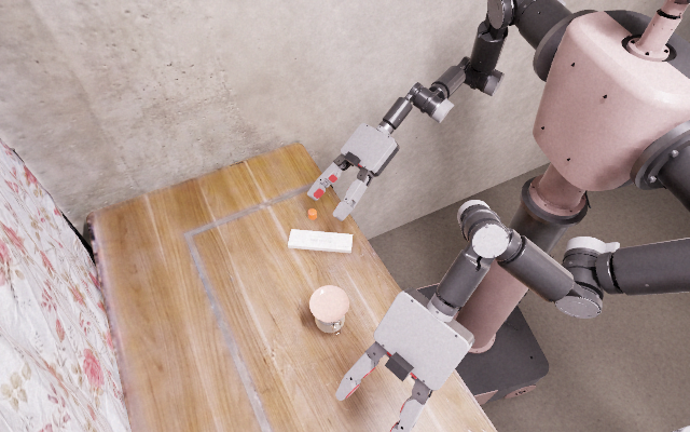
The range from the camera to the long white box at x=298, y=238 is 1.27 metres.
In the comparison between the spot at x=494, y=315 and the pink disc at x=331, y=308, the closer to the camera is the pink disc at x=331, y=308.
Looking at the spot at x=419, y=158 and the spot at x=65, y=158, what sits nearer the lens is the spot at x=65, y=158.
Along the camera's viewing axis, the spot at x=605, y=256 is 0.73 metres out.
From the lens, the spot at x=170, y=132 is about 1.28 metres away.
